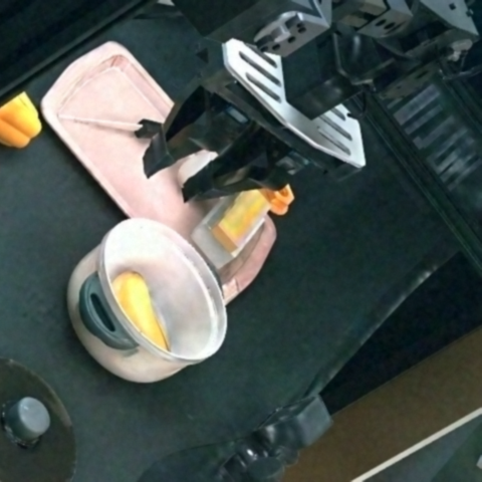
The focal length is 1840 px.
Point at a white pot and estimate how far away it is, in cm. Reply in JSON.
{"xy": [189, 322], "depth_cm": 137.9}
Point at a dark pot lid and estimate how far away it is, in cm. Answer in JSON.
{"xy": [4, 394], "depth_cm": 122.9}
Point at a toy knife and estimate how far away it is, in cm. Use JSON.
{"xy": [144, 127], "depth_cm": 147.9}
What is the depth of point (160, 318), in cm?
139.1
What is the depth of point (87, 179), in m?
1.425
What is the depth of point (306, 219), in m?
1.604
